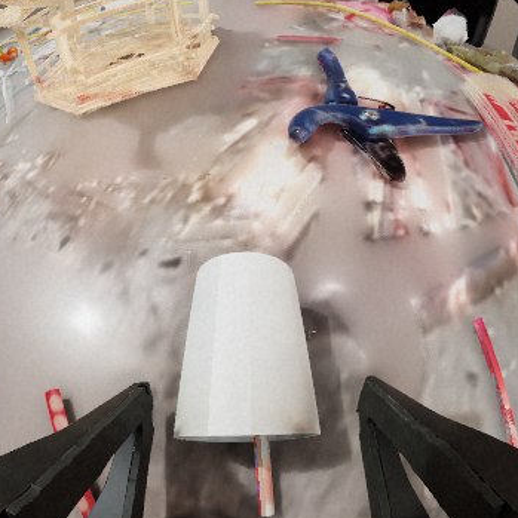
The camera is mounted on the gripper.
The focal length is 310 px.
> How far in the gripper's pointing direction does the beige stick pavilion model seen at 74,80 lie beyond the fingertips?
15 cm
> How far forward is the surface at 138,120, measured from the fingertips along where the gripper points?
15 cm
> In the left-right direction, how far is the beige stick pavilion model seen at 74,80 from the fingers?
14 cm left
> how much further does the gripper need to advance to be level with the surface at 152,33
31 cm
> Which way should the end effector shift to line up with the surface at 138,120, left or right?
Left
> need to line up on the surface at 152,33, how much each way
12 cm left and 23 cm up
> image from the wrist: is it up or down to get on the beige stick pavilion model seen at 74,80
Up
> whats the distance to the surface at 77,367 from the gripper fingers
8 cm
